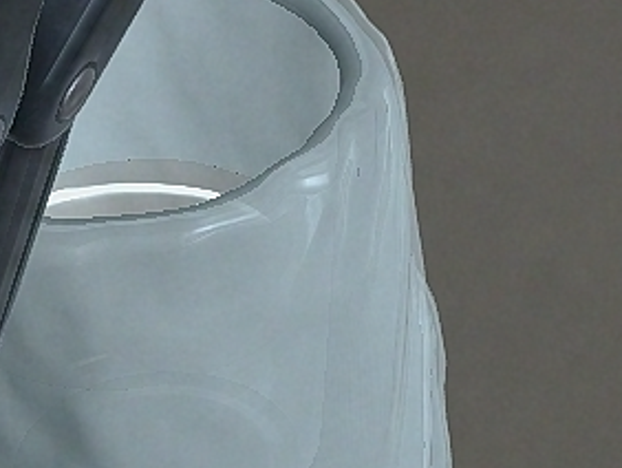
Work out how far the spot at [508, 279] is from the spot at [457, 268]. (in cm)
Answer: 0.7
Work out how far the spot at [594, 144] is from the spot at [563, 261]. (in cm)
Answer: 2.6
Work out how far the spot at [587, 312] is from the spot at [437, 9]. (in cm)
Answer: 7.2
